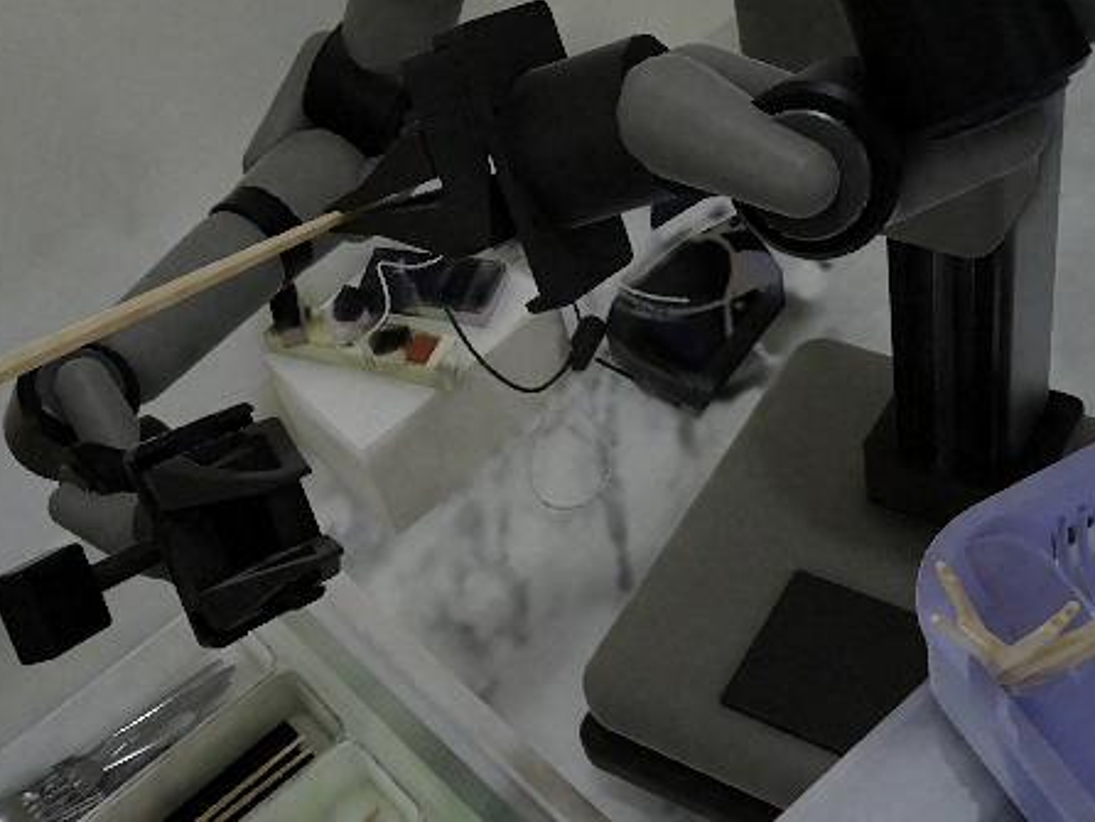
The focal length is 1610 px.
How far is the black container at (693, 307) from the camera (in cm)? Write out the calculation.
Actual size ≈ 15.8 cm
Opposite edges: (653, 266), (744, 358)
Apparent size = √((744 − 653)² + (358 − 266)²) = 129 px
Depth = focal length × actual size / apparent size = 1610 × 15.8 / 129 = 197.2 cm
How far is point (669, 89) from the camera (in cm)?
51.2
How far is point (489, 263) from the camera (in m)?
1.800
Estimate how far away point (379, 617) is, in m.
1.038
